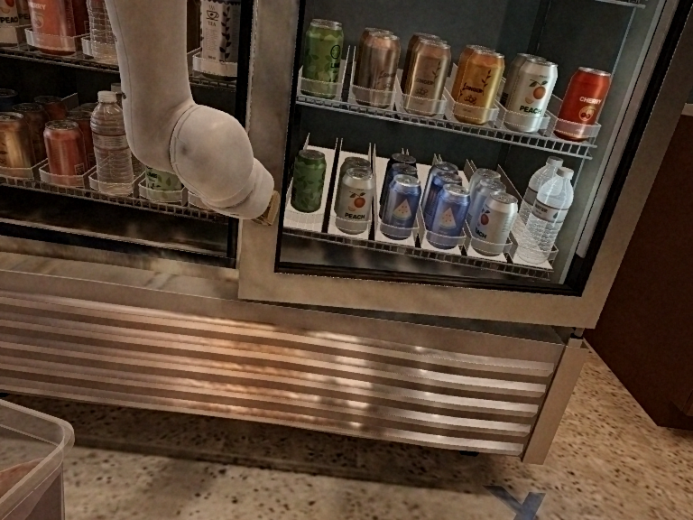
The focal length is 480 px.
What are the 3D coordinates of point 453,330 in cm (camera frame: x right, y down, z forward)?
(20.6, 13.6, 92.4)

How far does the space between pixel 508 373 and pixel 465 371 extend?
8.7 cm

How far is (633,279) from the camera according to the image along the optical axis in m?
1.656

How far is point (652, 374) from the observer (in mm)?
1500

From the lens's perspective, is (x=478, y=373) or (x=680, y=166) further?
(x=680, y=166)

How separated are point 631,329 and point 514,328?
924 millimetres

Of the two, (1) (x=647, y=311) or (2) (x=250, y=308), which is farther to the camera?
(1) (x=647, y=311)

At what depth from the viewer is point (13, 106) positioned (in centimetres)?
94.5

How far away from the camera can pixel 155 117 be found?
0.466 metres

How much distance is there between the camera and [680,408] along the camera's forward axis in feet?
4.494

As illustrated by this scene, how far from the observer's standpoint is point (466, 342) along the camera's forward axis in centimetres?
93.4

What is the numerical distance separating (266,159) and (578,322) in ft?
2.120

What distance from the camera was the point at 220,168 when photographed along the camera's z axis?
1.585 ft

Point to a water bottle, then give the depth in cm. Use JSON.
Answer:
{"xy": [116, 171], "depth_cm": 91.2}

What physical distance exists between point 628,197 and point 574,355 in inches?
12.50

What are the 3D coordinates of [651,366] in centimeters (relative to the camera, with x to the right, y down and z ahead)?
(96.0, 33.6, 150.8)

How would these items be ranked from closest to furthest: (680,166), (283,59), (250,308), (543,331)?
(283,59)
(250,308)
(543,331)
(680,166)

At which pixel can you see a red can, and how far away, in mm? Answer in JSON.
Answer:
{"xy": [62, 156], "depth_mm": 900}

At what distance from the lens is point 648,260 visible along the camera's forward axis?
1596 millimetres
